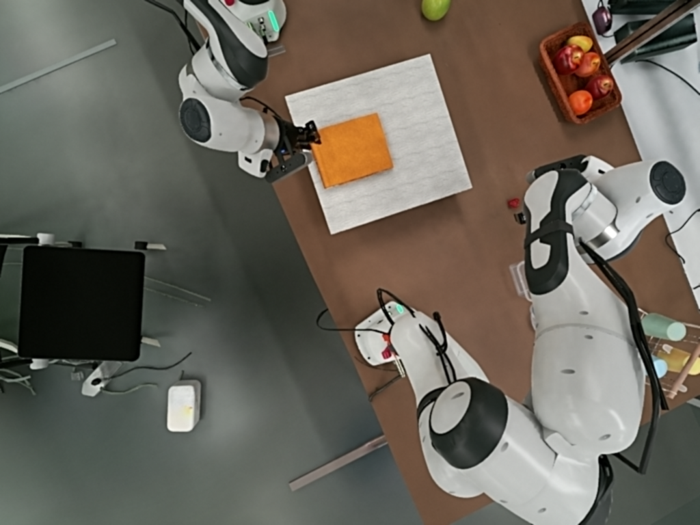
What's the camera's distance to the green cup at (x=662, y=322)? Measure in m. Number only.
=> 0.998
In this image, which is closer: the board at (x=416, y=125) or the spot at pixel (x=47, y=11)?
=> board at (x=416, y=125)
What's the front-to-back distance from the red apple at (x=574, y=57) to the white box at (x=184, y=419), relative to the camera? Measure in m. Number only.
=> 0.603
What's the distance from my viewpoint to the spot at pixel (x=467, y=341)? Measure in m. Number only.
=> 1.089
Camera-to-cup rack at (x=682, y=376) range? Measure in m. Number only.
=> 0.959
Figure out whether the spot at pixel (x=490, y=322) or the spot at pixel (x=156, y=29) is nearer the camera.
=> spot at pixel (x=490, y=322)
